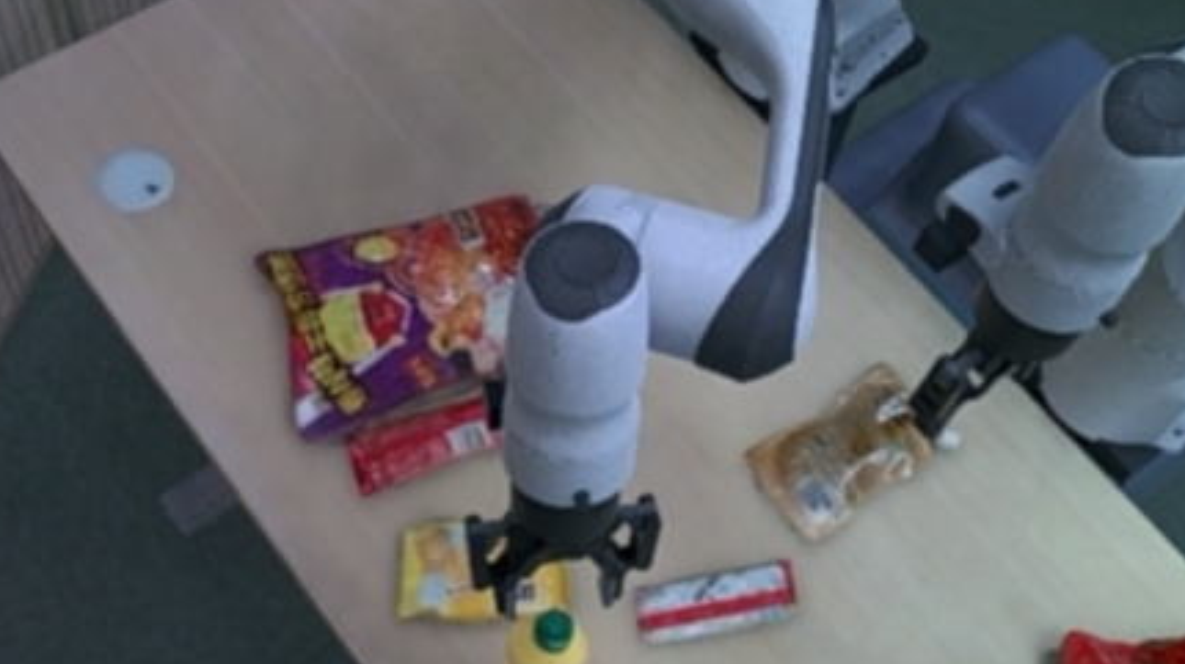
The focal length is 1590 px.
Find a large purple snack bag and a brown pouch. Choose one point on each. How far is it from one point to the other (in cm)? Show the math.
Large purple snack bag: pixel (434, 323), depth ≈ 151.5 cm
Brown pouch: pixel (808, 461), depth ≈ 151.0 cm
Difference across the image ≈ 37.9 cm
Depth difference = 151.5 − 151.0 = 0.5 cm
Distance = √(difference across the image² + depth difference²) = √(37.9² + 0.5²) = 37.9 cm
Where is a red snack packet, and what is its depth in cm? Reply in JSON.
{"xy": [434, 431], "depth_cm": 149.3}
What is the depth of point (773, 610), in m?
1.45
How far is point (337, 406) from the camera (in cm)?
148.7
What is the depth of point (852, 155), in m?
2.13
